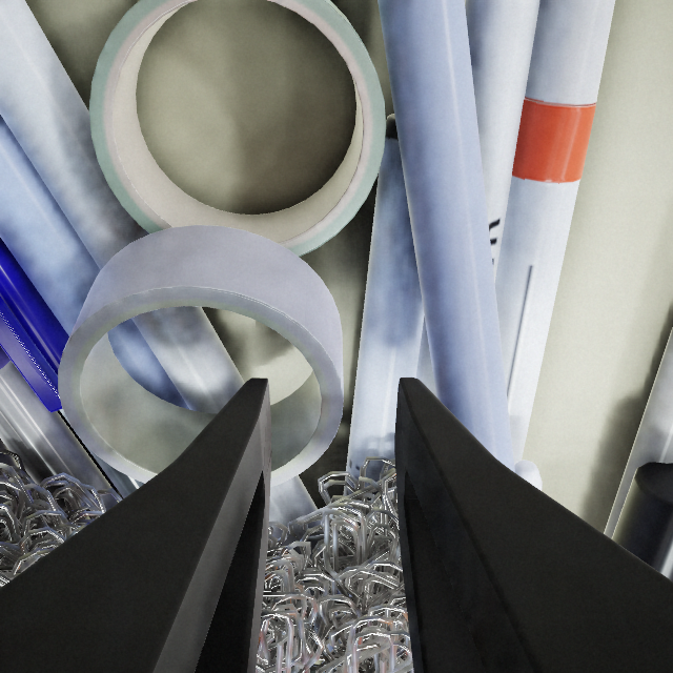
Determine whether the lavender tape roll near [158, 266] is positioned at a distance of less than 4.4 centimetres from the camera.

No.

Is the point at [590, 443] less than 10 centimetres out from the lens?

No.

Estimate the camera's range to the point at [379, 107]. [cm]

11.1

